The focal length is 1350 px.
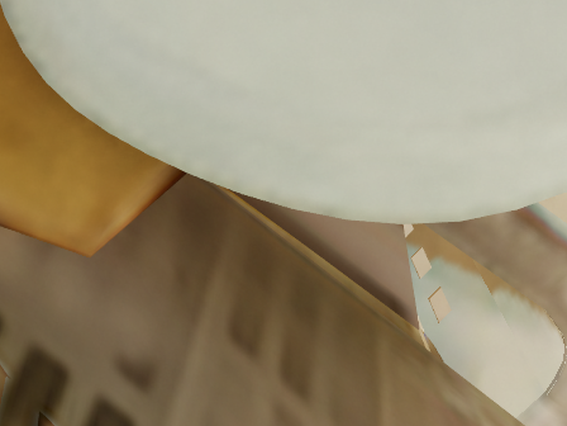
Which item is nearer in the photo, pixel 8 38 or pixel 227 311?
pixel 8 38

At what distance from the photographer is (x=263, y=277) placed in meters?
0.412

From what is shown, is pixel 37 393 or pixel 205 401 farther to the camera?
pixel 205 401

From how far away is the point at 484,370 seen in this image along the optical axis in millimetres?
579

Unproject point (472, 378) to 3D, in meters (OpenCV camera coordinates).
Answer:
(0.080, 0.071, 0.583)

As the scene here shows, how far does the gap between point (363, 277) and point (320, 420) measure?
0.590 ft

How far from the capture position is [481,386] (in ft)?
1.884

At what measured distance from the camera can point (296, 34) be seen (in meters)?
0.134

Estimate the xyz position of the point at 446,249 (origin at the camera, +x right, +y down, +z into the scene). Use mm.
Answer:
(78, 18, 661)

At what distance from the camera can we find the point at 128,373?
31.8 cm

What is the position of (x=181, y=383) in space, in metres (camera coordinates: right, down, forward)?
(-0.025, 0.042, 0.332)

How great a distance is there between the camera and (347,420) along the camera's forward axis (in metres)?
0.379

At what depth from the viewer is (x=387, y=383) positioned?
0.416 m

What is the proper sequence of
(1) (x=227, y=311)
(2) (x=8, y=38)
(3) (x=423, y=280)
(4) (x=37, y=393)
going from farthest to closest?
(3) (x=423, y=280) → (1) (x=227, y=311) → (4) (x=37, y=393) → (2) (x=8, y=38)

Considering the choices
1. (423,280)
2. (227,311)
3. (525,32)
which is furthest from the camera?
(423,280)

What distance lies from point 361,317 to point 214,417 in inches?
4.69

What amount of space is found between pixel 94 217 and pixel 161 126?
0.044m

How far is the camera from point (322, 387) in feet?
1.258

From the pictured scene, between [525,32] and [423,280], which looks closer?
[525,32]

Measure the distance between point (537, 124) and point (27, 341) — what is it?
0.606 feet

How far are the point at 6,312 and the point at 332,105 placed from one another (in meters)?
0.181

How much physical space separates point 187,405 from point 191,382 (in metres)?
0.010

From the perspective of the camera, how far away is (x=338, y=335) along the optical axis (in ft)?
1.371
